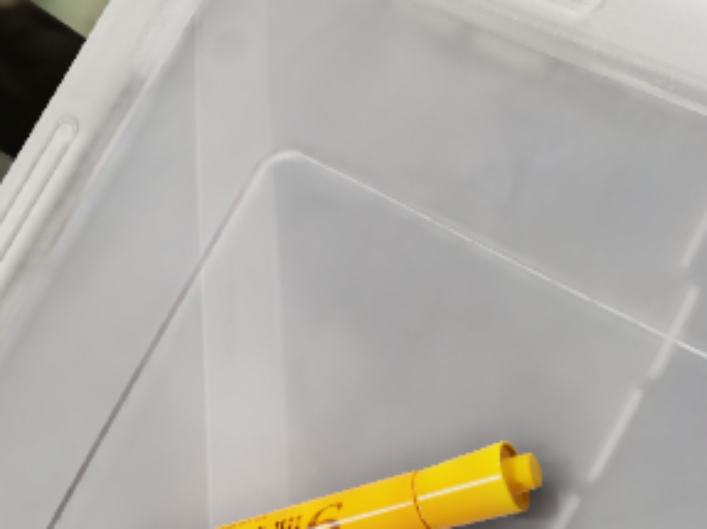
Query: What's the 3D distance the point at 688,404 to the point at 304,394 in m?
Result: Approximately 0.112 metres
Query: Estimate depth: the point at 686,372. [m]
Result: Approximately 0.418 metres
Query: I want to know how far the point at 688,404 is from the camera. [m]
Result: Approximately 0.415 metres
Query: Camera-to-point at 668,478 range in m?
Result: Approximately 0.412 metres
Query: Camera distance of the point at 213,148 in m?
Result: Approximately 0.512 metres
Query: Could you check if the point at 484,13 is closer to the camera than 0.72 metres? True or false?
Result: True
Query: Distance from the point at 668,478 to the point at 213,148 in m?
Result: Approximately 0.180 metres
